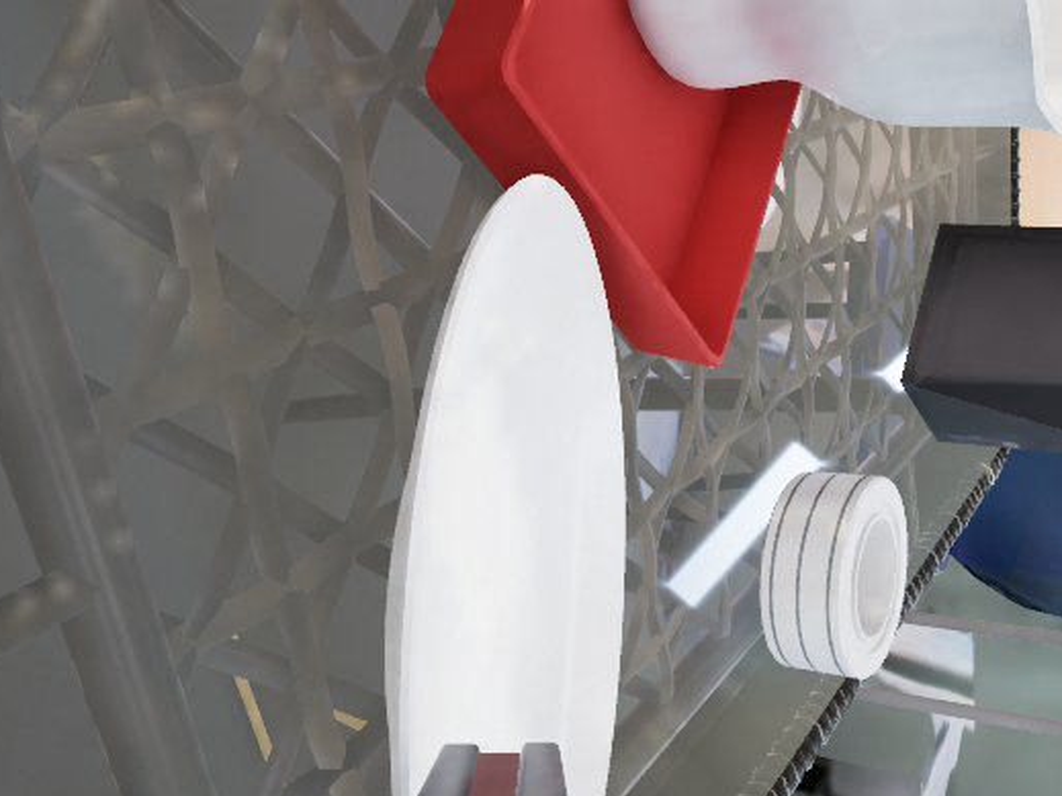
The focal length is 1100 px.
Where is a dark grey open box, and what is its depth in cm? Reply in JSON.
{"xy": [1022, 350], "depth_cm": 44.9}
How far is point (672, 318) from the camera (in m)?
0.253
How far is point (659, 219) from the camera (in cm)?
28.0
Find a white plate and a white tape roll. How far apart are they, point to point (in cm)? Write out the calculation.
White plate: pixel (506, 342), depth ≈ 20.1 cm
White tape roll: pixel (815, 565), depth ≈ 34.4 cm
Gap across the image ≈ 10.1 cm
Depth gap = 34.4 − 20.1 = 14.3 cm
Total distance = √(gap across the image² + depth gap²) = √(10.1² + 14.3²) = 17.5 cm
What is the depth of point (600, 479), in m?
0.262
